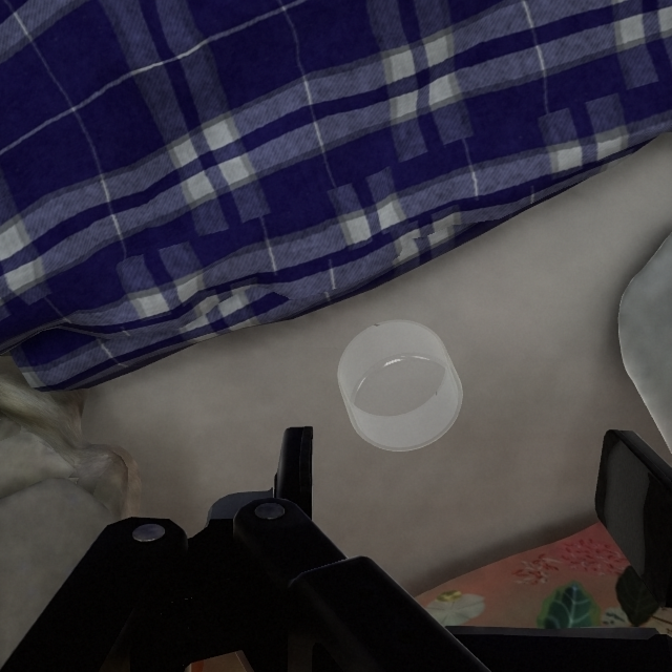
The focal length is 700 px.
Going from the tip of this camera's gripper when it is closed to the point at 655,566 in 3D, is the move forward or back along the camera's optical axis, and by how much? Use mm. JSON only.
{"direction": "back", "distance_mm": 35}

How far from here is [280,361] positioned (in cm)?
27.6

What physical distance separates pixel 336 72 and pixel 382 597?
0.169 metres

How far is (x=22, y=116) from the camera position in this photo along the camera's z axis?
0.596 ft

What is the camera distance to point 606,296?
0.925 feet

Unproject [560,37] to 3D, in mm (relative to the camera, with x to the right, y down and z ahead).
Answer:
(68, -90, 213)

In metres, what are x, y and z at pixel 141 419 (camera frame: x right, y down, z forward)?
(-0.077, 0.033, 0.280)

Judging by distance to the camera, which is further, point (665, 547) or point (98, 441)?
point (98, 441)

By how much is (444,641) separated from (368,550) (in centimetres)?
25.7

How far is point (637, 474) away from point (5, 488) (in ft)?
0.534

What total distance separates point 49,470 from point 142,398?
81 millimetres

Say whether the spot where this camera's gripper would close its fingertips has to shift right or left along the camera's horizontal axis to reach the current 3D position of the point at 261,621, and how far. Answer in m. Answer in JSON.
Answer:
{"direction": "left", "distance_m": 0.039}

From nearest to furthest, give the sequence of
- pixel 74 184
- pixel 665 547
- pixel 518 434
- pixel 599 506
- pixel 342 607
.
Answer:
pixel 342 607
pixel 665 547
pixel 599 506
pixel 74 184
pixel 518 434

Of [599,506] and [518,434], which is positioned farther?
[518,434]

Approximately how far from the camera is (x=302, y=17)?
0.204m

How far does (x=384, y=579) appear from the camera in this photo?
9.2 centimetres

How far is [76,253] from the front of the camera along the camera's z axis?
194mm

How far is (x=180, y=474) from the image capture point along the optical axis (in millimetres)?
295

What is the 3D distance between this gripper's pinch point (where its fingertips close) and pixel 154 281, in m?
0.098

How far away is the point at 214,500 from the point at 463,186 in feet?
0.559

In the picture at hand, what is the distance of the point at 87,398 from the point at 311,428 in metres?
0.149

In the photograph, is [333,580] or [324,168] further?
[324,168]

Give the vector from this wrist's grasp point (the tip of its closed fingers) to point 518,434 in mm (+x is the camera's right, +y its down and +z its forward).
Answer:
(53, 15, 141)

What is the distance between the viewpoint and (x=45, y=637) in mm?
86

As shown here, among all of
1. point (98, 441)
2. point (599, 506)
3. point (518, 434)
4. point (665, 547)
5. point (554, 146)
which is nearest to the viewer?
point (665, 547)

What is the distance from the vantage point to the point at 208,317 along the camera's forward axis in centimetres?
22.4

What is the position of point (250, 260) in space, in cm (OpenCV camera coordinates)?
(-2.6, -2.3, 21.7)
